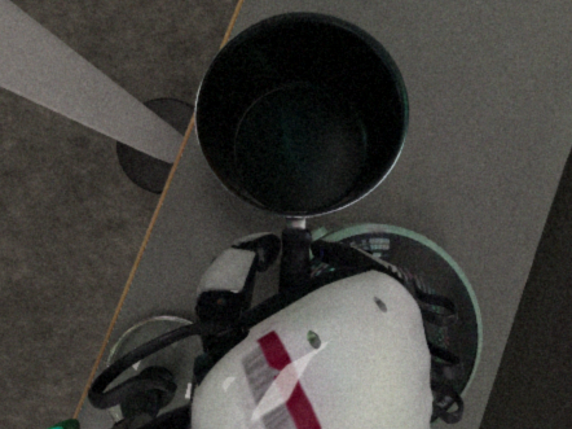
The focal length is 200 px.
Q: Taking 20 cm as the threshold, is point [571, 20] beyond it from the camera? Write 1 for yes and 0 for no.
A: 1
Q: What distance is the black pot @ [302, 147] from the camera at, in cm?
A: ~25.9 cm
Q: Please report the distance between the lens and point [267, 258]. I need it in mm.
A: ~161 mm
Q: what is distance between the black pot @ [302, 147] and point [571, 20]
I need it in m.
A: ~0.523 m
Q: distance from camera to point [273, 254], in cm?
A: ~17.0 cm
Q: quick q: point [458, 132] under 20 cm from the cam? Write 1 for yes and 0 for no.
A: 0
